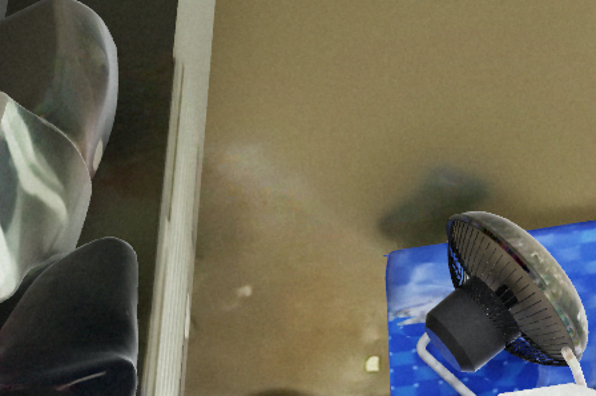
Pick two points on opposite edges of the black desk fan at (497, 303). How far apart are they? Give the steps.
True size ≈ 14.2 cm
Endpoints: (439, 303), (581, 303)
Apparent size = 581 - 439 = 142 px
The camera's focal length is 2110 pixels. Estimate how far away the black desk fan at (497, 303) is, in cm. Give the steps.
Distance from the camera = focal length × true size / apparent size = 2110 × 14.2 / 142 = 211.0 cm
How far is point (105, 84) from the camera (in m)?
2.61
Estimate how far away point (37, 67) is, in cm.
251.2
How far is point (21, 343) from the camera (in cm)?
239.8
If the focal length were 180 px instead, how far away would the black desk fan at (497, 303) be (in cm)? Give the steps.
Distance from the camera = focal length × true size / apparent size = 180 × 14.2 / 142 = 18.0 cm
